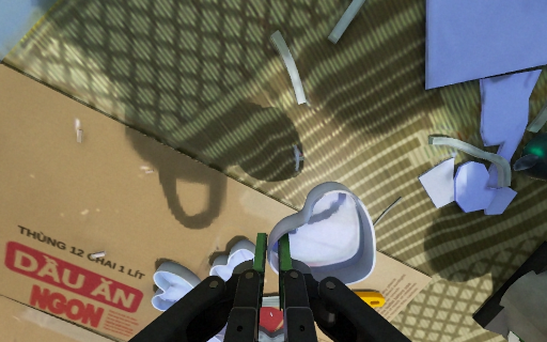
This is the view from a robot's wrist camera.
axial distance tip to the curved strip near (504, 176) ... 0.101 m
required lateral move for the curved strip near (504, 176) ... Right
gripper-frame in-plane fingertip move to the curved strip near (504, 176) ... Right 0.302 m and up 0.027 m
